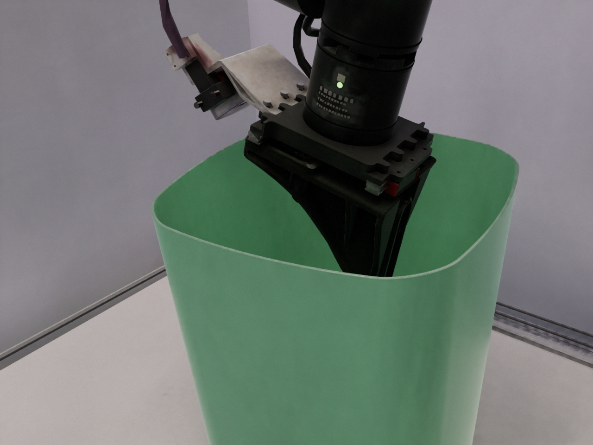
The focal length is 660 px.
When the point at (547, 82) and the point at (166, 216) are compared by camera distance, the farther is the point at (547, 82).
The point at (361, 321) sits 343 mm from the camera.
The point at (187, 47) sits 418 mm from the camera.
